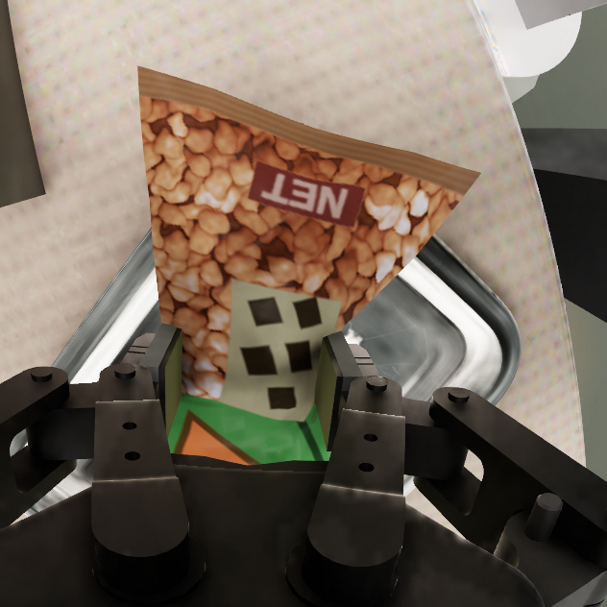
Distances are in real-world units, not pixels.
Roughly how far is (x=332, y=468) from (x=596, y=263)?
41.9 cm

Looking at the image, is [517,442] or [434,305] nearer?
[517,442]

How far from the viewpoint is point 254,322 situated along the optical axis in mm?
131

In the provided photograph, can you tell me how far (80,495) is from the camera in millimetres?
70

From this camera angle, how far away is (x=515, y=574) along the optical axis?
6.1 cm

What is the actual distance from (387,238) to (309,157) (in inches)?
1.26

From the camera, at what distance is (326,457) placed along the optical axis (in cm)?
15.4

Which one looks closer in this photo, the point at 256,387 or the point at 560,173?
the point at 256,387

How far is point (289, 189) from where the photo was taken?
126mm

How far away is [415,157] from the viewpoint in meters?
0.143

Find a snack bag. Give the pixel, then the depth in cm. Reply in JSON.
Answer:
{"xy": [252, 266], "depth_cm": 12.8}

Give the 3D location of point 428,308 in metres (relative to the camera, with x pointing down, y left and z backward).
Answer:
(0.003, -0.061, -0.240)

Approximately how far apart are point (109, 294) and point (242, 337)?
10.2 cm

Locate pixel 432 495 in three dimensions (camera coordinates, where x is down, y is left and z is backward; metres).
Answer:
(0.045, -0.031, -0.110)

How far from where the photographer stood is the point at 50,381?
0.327 feet

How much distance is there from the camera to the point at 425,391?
255mm

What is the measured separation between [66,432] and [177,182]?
7.0 centimetres

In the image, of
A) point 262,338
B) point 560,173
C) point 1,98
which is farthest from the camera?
point 560,173
